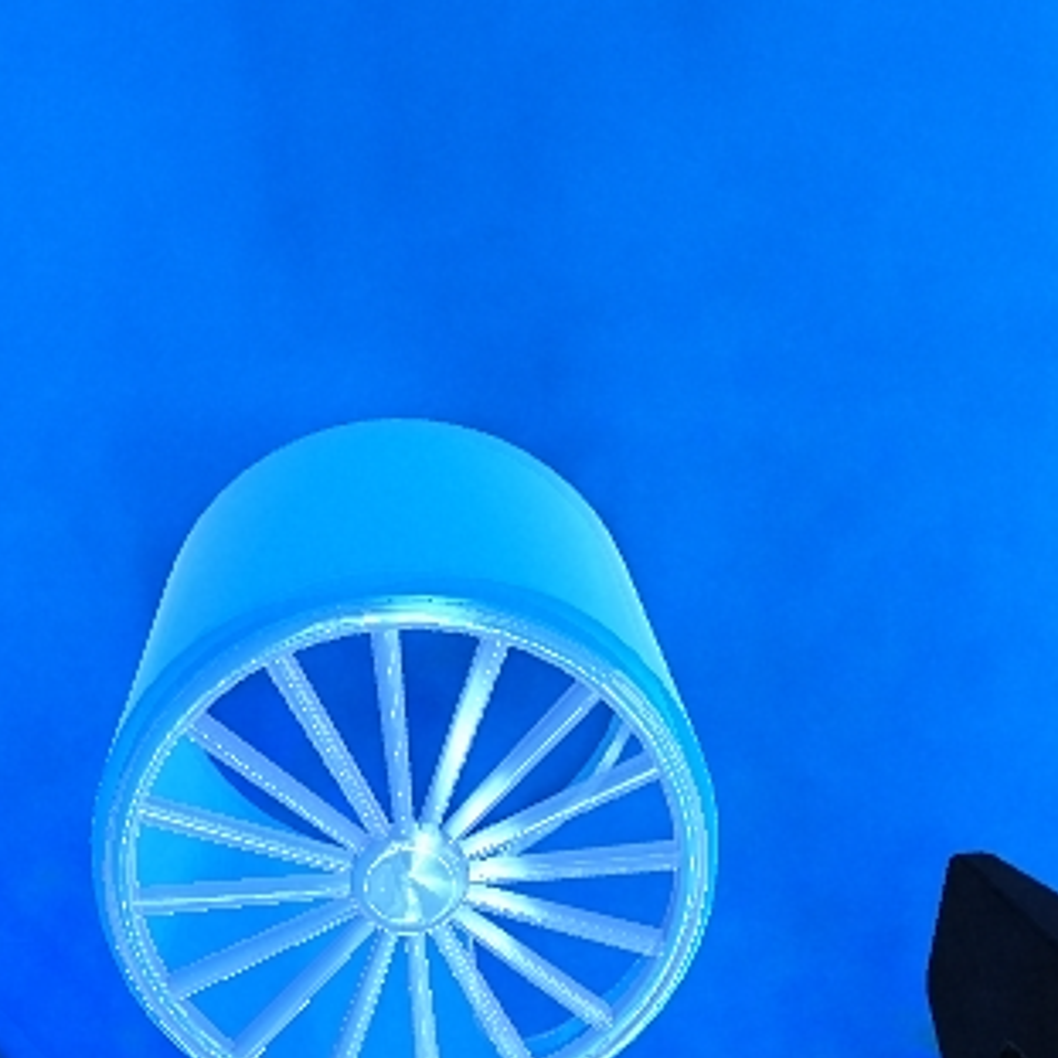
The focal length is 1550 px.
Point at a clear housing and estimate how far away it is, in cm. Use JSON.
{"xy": [450, 542], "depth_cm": 13.1}
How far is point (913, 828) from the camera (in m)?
0.19
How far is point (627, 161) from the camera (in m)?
0.16
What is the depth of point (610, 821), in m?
0.19
